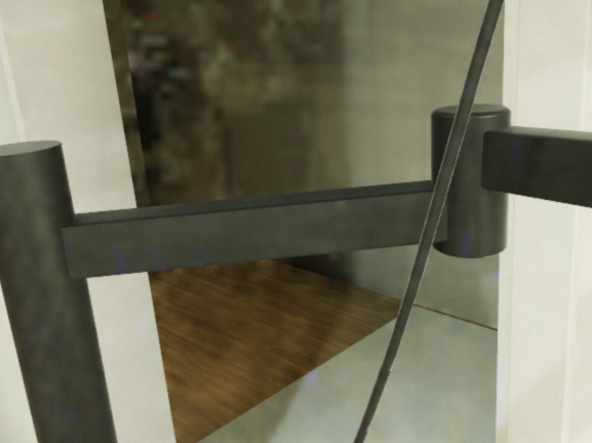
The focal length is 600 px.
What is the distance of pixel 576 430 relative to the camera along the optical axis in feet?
1.46

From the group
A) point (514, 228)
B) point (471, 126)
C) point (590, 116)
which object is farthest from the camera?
point (514, 228)

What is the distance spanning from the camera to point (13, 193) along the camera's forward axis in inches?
9.39

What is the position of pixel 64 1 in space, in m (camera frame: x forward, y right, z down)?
(1.031, -0.397, -0.377)

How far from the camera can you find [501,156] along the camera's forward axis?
24.5 cm

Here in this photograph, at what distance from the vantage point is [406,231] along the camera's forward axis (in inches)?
10.48

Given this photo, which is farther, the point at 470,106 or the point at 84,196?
the point at 84,196

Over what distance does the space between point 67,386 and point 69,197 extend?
0.08 metres

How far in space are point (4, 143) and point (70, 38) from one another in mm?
244

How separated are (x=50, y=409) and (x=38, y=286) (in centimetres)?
5.9

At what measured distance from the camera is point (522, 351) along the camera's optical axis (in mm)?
445

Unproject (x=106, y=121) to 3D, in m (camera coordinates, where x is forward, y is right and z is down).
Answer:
(1.120, -0.353, -0.186)

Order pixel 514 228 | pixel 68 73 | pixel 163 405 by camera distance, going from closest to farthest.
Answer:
pixel 514 228
pixel 68 73
pixel 163 405

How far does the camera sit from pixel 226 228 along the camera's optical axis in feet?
0.85

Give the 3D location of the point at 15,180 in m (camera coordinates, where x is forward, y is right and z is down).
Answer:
(0.237, -0.110, -0.016)

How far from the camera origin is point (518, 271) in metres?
0.43

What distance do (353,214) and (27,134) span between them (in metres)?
0.91

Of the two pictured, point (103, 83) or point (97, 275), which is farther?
point (103, 83)

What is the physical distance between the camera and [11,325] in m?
0.26

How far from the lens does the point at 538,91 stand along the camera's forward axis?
38.5 cm

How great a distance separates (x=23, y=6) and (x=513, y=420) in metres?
0.95

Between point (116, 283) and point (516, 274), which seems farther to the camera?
point (116, 283)

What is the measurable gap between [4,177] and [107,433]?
0.426ft
